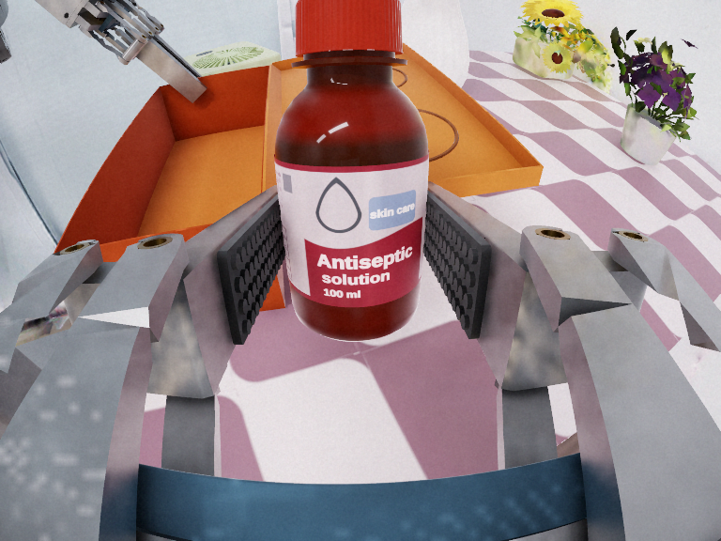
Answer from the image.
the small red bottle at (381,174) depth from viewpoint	8.7 centimeters
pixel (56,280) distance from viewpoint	3.9 centimeters
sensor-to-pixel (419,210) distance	10.1 centimeters
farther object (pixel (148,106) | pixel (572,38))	pixel (572,38)
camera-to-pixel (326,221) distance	9.2 centimeters
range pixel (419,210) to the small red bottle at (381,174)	1.9 centimeters
